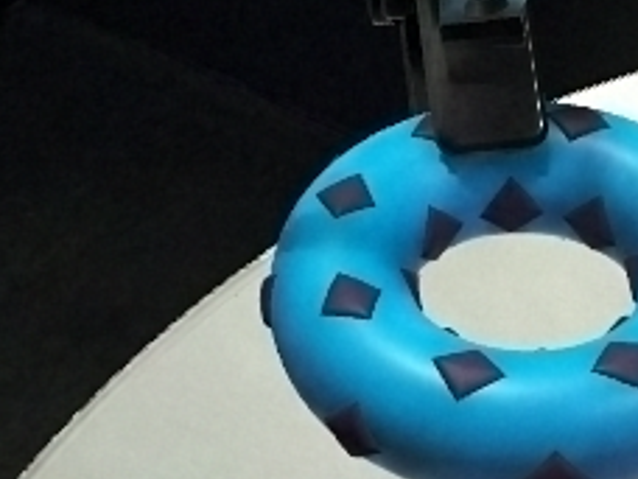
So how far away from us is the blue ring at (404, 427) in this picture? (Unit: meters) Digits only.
0.35
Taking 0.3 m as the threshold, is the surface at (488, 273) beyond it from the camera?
Yes
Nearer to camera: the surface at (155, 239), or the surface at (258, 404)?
surface at (258, 404)
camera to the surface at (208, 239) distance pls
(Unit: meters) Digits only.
2.35
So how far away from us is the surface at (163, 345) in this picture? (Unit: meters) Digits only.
0.67
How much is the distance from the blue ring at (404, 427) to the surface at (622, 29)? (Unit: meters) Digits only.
1.81
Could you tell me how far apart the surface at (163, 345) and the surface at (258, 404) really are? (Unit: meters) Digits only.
0.04
